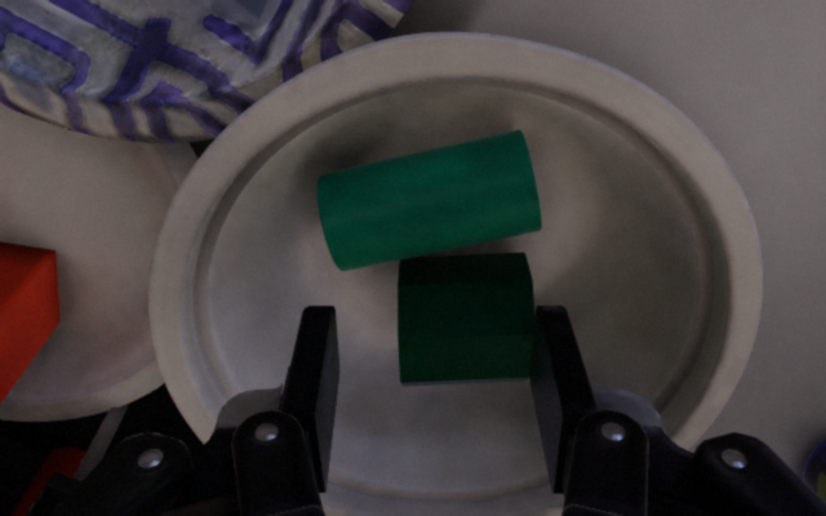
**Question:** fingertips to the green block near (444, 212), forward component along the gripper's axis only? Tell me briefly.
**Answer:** Approximately 1.4 inches.

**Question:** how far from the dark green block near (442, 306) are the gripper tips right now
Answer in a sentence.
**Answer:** The fingertips are 1.4 inches from the dark green block near (442, 306).

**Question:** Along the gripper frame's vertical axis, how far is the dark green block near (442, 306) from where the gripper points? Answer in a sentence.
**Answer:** The TCP, moving up or down in the end effector's frame to center on the dark green block near (442, 306), needs to go 0.6 inches down.

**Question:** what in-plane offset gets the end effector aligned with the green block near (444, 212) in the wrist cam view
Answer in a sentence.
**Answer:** Slide 0.2 inches right and 0.5 inches up.

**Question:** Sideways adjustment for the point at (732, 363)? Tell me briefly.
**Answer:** Roughly 3.1 inches right.

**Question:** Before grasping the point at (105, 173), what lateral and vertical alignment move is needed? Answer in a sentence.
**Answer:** That's 3.9 inches left and 0.4 inches up.

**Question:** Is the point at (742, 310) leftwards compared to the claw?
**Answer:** No

